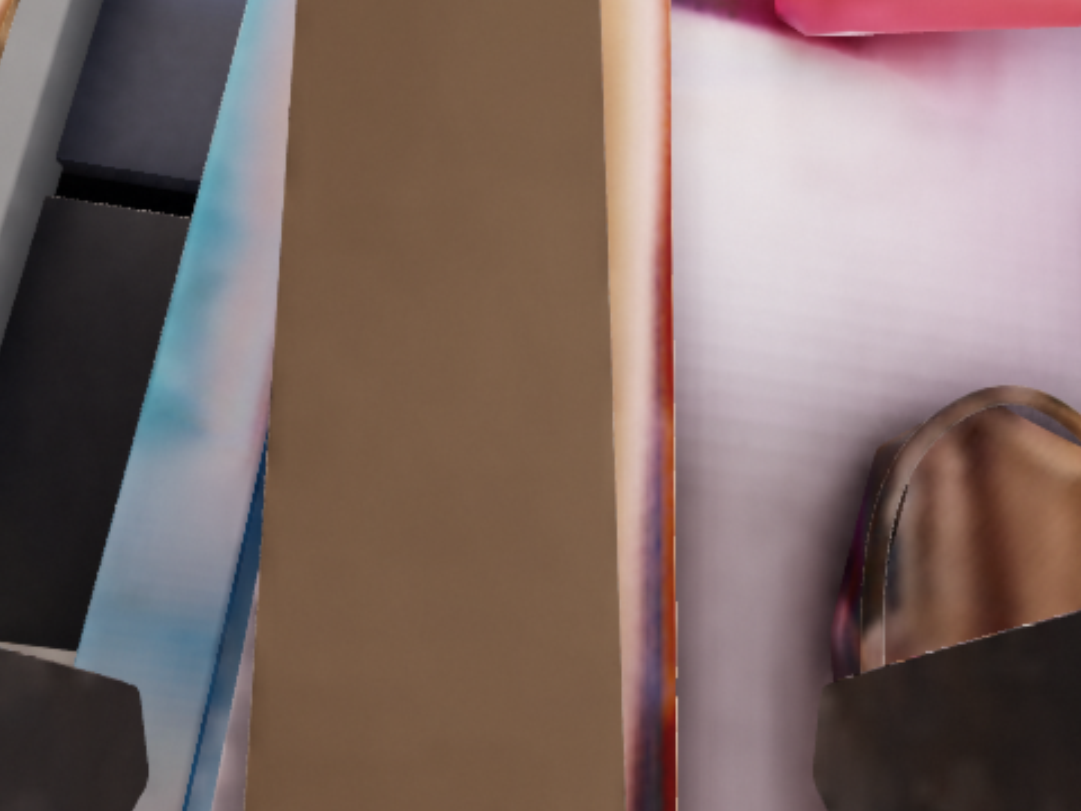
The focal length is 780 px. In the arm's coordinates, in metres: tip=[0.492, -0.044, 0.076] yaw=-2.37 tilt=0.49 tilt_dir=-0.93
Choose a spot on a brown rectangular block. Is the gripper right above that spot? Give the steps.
Brown rectangular block: pixel (424, 217)
Going straight down, the gripper lands at: (469, 678)
Error right in the image ≈ -0.009 m
Error up in the image ≈ 0.072 m
Image right, in the arm's axes = (cos(yaw), sin(yaw)) = (cos(-2.37), sin(-2.37)) = (-0.717, -0.697)
Image up, in the arm's axes = (-sin(yaw), cos(yaw)) = (0.697, -0.717)
Move = error right · image right + error up · image up = -0.009 · (-0.717, -0.697) + 0.072 · (0.697, -0.717) = (0.057, -0.045) m
Target = tip + move = (0.492, -0.044) + (0.057, -0.045) = (0.549, -0.089) m
Length of the move = √(0.057² + (-0.045)²) = 0.073 m
Lined up (within 0.02 m)? 0.073 ≥ 0.02, so no
